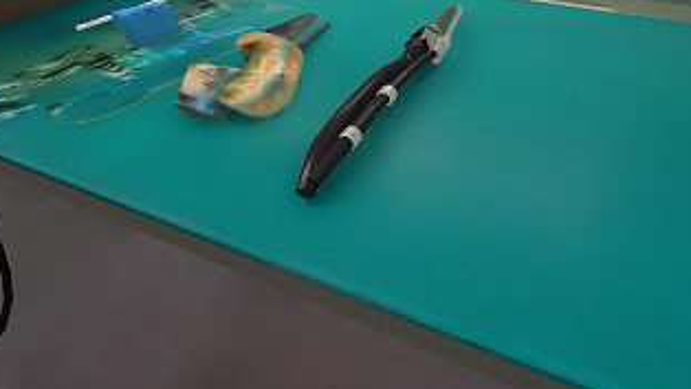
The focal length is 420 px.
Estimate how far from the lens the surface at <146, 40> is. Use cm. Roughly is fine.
27

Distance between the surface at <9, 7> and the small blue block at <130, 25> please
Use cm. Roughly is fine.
11

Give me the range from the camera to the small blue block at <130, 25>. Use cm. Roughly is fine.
26

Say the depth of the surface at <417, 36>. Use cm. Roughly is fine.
24

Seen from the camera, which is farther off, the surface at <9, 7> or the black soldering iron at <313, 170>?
surface at <9, 7>

